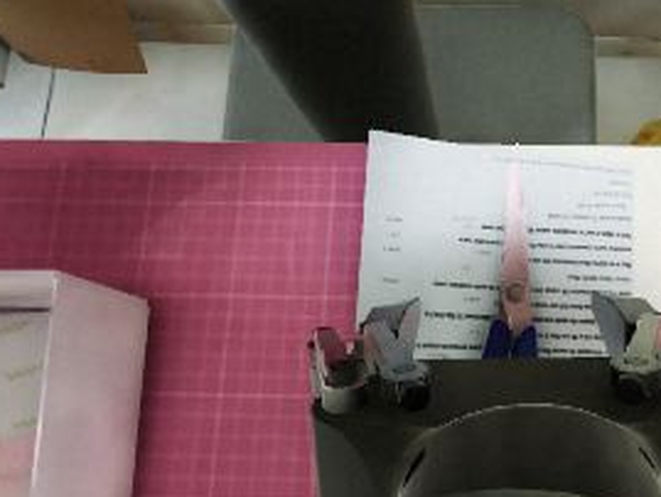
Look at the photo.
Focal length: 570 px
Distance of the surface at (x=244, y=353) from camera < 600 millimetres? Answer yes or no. yes
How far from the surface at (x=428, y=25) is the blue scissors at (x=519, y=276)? 699 millimetres
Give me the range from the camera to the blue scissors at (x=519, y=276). 281 millimetres
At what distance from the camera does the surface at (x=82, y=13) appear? 1177 millimetres
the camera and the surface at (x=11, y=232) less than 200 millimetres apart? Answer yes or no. no
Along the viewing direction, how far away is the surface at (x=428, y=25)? 878 millimetres
